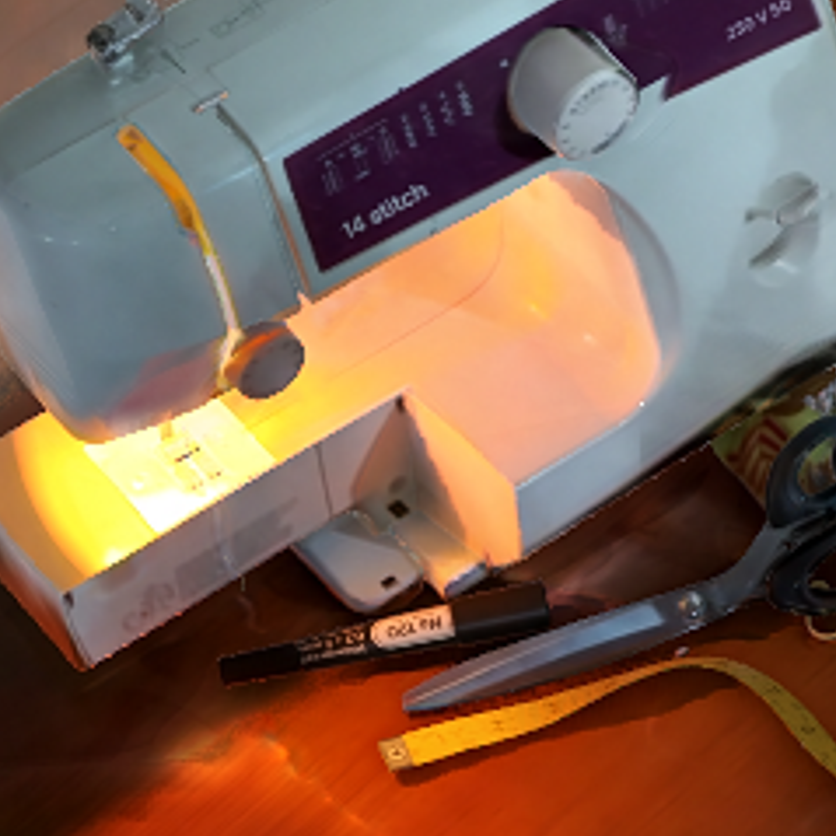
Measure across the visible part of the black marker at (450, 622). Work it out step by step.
Physical size ≈ 10.8 cm
Edges: (297, 654), (548, 603)
Apparent size = √((548 - 297)² + (654 - 603)²) = 256 px
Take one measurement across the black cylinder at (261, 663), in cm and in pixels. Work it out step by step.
Physical size ≈ 3.3 cm
Edges: (220, 672), (296, 657)
Apparent size = √((296 - 220)² + (672 - 657)²) = 77 px
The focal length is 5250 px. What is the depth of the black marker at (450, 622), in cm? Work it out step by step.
Distance from the camera = focal length · physical size / apparent size = 5250 · 10.8 / 256 = 221.5 cm
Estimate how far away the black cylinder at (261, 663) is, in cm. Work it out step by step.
Distance from the camera = focal length · physical size / apparent size = 5250 · 3.3 / 77 = 225.0 cm
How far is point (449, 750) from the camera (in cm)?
218.3
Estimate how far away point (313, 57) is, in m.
2.03
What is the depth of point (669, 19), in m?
2.09
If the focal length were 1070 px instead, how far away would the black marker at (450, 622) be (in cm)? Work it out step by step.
Distance from the camera = focal length · physical size / apparent size = 1070 · 10.8 / 256 = 45.1 cm
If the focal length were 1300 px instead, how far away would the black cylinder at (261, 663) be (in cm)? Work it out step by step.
Distance from the camera = focal length · physical size / apparent size = 1300 · 3.3 / 77 = 55.7 cm
